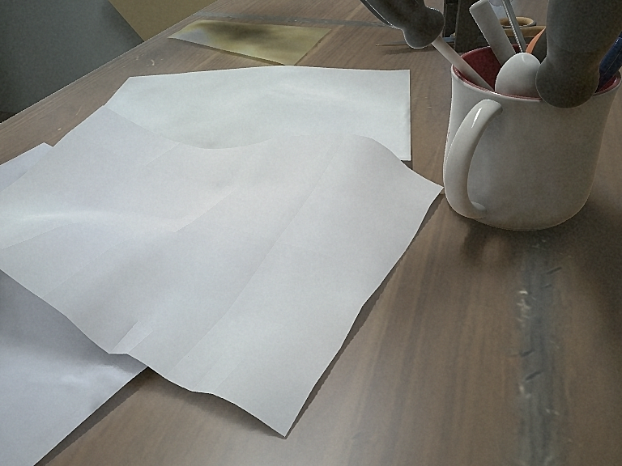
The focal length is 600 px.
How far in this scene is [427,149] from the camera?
0.468 metres

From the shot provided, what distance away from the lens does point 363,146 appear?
409mm

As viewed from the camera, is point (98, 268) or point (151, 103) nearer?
point (98, 268)

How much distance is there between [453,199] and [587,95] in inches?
3.35

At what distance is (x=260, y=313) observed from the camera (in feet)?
1.025

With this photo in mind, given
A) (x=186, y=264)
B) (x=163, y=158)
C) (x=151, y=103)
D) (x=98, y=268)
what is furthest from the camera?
(x=151, y=103)

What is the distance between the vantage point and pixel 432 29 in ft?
1.037

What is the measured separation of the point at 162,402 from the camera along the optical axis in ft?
0.898

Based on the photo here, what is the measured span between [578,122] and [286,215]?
174 millimetres

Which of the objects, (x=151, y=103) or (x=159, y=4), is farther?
(x=159, y=4)

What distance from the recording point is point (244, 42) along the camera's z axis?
0.704 metres

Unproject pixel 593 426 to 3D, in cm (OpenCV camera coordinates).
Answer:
(12.0, 8.2, 25.4)

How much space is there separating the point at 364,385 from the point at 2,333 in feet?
0.621

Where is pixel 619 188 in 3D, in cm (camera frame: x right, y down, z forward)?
(21.1, -3.1, 40.9)

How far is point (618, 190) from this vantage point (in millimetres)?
407

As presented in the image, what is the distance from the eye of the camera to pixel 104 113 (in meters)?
0.486

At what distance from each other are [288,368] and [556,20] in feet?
0.629
